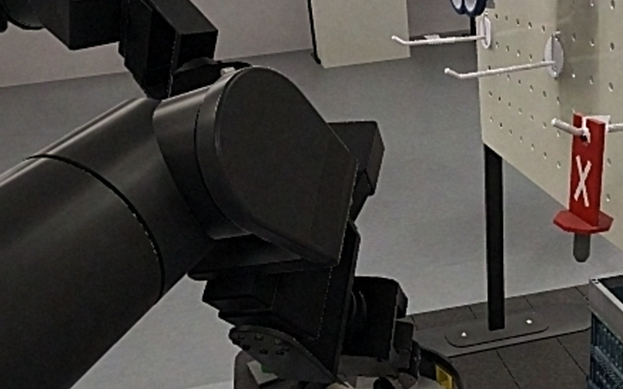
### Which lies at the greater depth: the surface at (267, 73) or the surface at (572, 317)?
The surface at (572, 317).

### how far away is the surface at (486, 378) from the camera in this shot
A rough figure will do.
About 0.81 meters.

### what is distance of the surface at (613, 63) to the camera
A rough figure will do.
About 0.47 meters.

